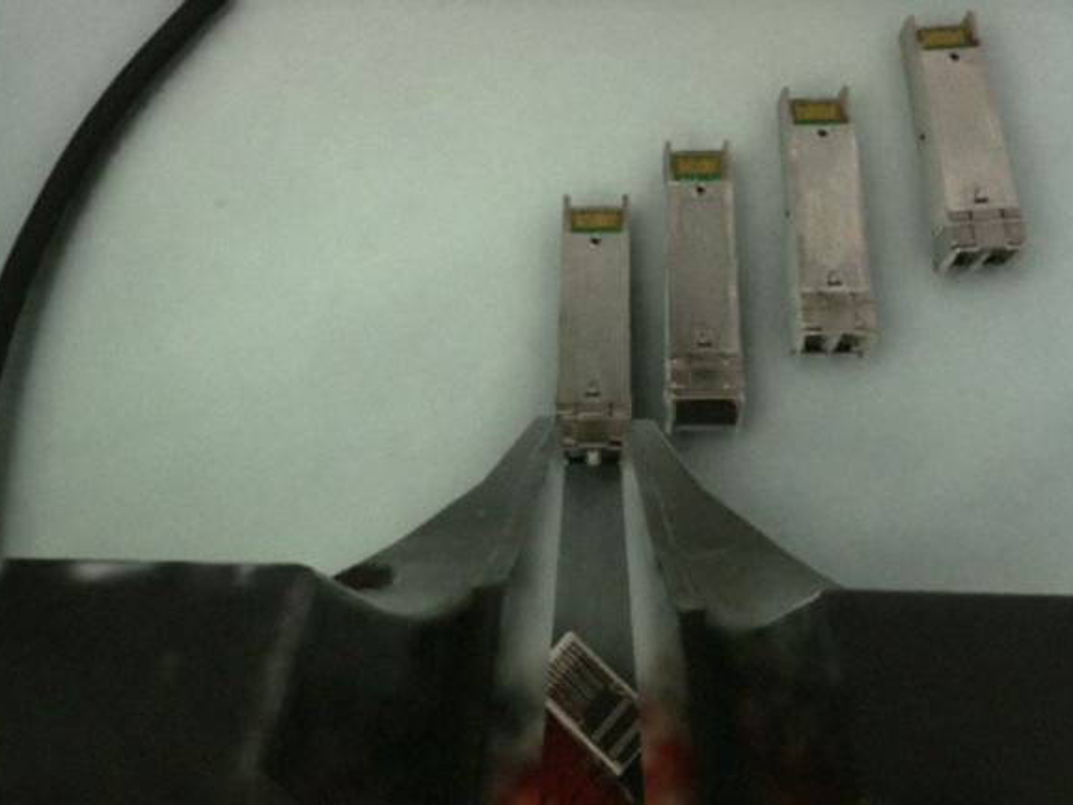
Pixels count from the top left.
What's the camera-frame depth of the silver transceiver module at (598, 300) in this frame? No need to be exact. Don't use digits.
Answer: Six inches
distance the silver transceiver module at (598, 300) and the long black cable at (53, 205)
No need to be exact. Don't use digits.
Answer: Five inches
